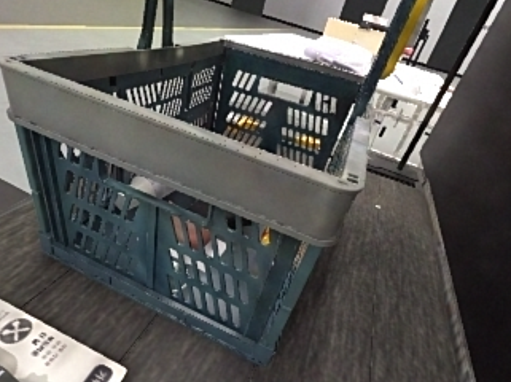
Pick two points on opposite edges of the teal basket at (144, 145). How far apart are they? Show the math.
Physical size ~ 19.2 cm
Opposite edges: (1, 75), (364, 181)
Size in the image = sqrt((364 - 1)**2 + (181 - 75)**2) = 378 px
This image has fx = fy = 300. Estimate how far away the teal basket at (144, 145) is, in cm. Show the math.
Depth = focal length * physical size / size in the image = 300 * 19.2 / 378 = 15.2 cm
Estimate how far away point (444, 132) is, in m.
0.526
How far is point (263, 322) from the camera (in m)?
0.199
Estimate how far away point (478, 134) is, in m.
0.396
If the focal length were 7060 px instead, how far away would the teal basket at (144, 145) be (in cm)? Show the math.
Depth = focal length * physical size / size in the image = 7060 * 19.2 / 378 = 358.6 cm
